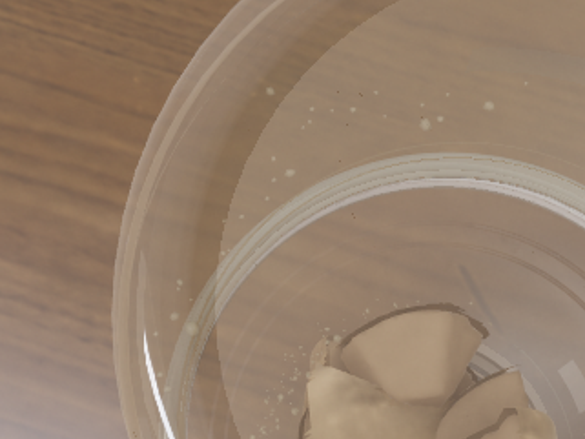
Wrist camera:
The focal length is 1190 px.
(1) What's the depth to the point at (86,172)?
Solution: 34.0 centimeters
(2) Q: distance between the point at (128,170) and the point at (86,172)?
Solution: 1.2 centimeters
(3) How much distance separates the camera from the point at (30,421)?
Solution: 32.3 centimeters
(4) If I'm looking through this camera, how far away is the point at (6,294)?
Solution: 33.2 centimeters
